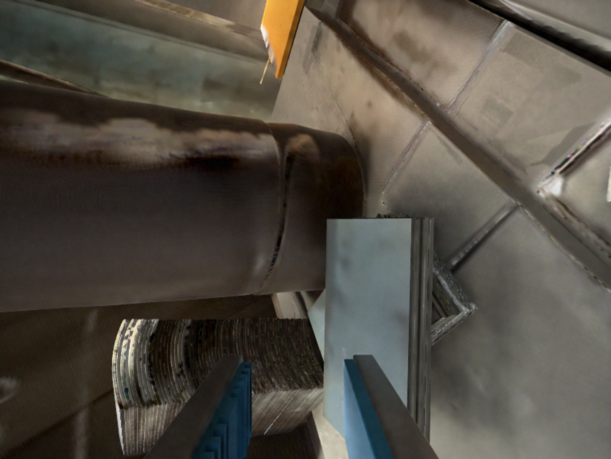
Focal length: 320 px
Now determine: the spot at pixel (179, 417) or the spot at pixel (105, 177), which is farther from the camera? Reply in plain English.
Probably the spot at pixel (105, 177).
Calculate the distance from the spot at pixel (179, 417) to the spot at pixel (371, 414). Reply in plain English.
Just about 3.7 cm.
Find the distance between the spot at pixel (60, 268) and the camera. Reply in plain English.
Approximately 16.6 cm.
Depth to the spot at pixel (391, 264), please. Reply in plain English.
It's roughly 13.4 cm from the lens.
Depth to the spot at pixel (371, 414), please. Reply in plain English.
Estimated at 6.3 cm.
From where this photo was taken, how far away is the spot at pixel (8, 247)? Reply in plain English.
15.2 cm.
